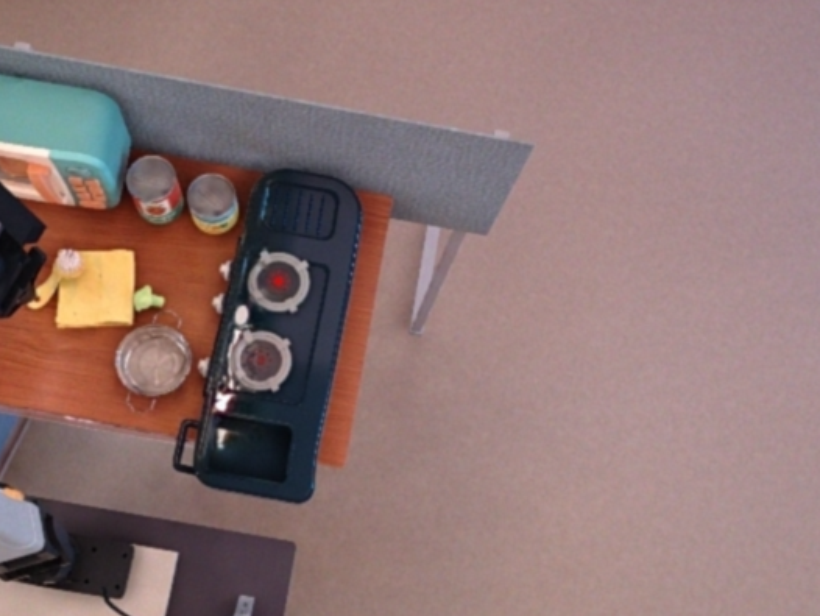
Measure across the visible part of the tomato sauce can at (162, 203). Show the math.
Real size ≈ 6.4 cm
Edges: (138, 211), (183, 198)
Apparent size = sqrt((183 - 138)^2 + (211 - 198)^2) = 47 px
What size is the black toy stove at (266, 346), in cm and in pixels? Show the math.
Real size ≈ 45.0 cm
Edges: (240, 494), (299, 170)
Apparent size = sqrt((299 - 240)^2 + (494 - 170)^2) = 329 px
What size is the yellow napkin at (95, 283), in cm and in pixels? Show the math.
Real size ≈ 10.6 cm
Edges: (95, 251), (95, 325)
Apparent size = 325 - 251 = 74 px
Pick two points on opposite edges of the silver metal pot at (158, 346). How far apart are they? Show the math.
Real size ≈ 9.9 cm
Edges: (118, 376), (191, 354)
Apparent size = sqrt((191 - 118)^2 + (376 - 354)^2) = 76 px
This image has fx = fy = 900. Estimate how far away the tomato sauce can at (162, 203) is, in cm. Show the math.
Distance from the camera = focal length * real size / apparent size = 900 * 6.4 / 47 = 122.6 cm
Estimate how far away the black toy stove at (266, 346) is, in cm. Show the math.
Distance from the camera = focal length * real size / apparent size = 900 * 45.0 / 329 = 123.1 cm
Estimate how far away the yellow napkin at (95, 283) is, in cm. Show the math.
Distance from the camera = focal length * real size / apparent size = 900 * 10.6 / 74 = 128.9 cm
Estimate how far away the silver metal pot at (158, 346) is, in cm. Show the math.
Distance from the camera = focal length * real size / apparent size = 900 * 9.9 / 76 = 117.2 cm
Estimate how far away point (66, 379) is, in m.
1.216
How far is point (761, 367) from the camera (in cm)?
201.1
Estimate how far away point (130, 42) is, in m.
2.133
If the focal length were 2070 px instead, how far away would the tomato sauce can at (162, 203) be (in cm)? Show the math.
Distance from the camera = focal length * real size / apparent size = 2070 * 6.4 / 47 = 281.9 cm
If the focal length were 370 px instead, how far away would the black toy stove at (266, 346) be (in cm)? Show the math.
Distance from the camera = focal length * real size / apparent size = 370 * 45.0 / 329 = 50.6 cm
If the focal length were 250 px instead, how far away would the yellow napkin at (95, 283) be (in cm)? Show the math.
Distance from the camera = focal length * real size / apparent size = 250 * 10.6 / 74 = 35.8 cm
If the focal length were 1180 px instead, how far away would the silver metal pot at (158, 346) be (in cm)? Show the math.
Distance from the camera = focal length * real size / apparent size = 1180 * 9.9 / 76 = 153.7 cm
